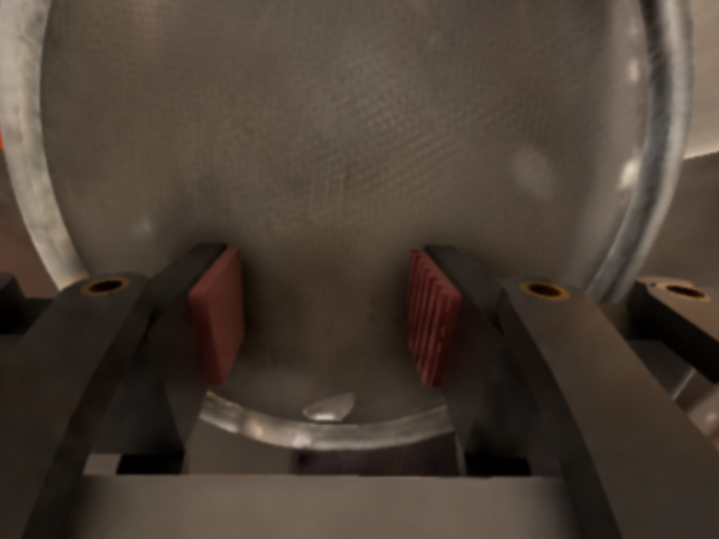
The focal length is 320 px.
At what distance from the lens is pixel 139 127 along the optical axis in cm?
7.3

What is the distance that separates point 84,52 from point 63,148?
0.067 feet

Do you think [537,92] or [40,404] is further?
[537,92]

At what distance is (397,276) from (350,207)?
0.020 m

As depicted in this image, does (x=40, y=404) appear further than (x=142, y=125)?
No

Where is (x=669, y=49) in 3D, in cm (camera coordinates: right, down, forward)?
(6.3, -4.4, 8.3)

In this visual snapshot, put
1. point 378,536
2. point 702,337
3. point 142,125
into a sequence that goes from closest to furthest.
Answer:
1. point 378,536
2. point 702,337
3. point 142,125

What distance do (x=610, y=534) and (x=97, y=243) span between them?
0.321ft

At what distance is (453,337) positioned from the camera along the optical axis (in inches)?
2.40

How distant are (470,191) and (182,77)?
0.070m

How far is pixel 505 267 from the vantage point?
0.280 ft

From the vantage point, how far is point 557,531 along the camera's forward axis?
0.021 m

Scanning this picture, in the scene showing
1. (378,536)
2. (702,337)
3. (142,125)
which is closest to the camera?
(378,536)

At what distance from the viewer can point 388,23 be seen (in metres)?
0.079

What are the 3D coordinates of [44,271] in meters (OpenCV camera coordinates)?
(-0.166, 0.002, 0.152)

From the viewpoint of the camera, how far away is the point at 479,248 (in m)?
0.084

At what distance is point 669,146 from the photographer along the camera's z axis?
8.4 centimetres

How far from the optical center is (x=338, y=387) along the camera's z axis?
0.082 meters

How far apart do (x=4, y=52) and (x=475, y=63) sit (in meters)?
0.098

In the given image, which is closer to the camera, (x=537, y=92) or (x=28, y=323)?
(x=28, y=323)

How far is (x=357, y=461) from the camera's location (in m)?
0.174

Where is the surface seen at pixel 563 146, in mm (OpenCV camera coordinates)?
(45, -26, 86)
